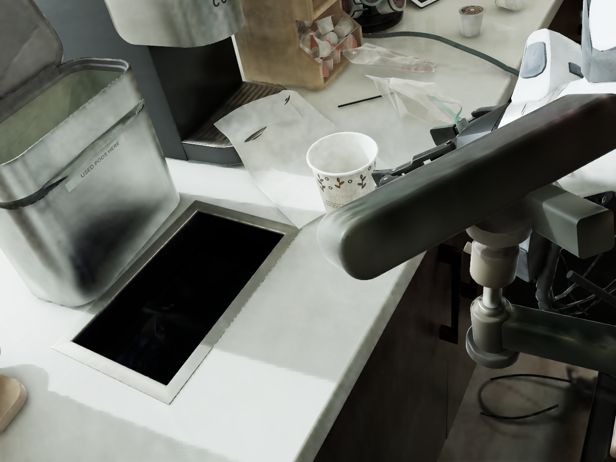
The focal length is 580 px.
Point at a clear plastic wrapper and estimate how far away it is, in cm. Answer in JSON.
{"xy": [400, 62], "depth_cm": 104.0}
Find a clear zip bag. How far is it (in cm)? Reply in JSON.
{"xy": [444, 108], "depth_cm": 85.4}
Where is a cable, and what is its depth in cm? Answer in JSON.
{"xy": [415, 34], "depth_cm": 108.3}
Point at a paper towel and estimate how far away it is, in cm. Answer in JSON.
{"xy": [283, 159], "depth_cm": 89.0}
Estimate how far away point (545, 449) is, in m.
1.380
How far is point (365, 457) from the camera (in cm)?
78.2
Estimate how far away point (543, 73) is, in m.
0.441
